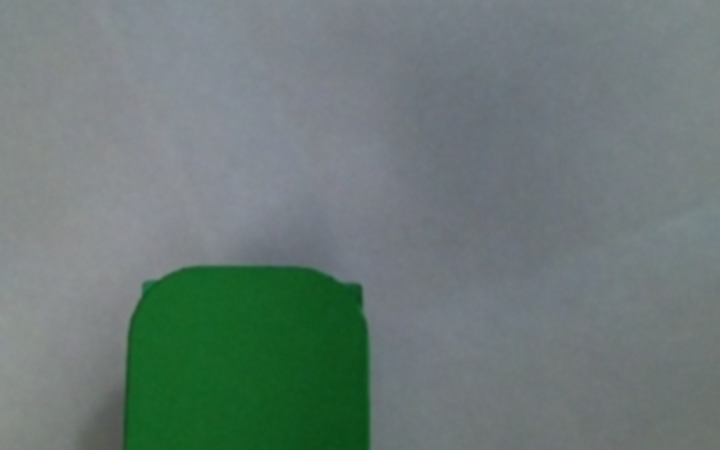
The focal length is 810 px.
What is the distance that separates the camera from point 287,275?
93 millimetres

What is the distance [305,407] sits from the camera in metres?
0.09

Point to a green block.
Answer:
(215, 427)

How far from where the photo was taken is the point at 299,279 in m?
0.09

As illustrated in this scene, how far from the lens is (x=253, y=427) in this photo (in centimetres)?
8.9

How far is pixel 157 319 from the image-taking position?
0.09 meters

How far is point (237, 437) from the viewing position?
88 mm

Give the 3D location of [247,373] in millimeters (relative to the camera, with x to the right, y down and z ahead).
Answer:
(-13, 17, 90)

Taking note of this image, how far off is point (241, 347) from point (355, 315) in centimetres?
1.4

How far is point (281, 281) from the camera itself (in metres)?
0.09

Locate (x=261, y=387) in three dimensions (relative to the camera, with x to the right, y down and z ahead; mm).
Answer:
(-11, 18, 90)

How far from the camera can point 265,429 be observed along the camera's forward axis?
8.9 cm

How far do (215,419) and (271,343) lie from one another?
1.1 cm
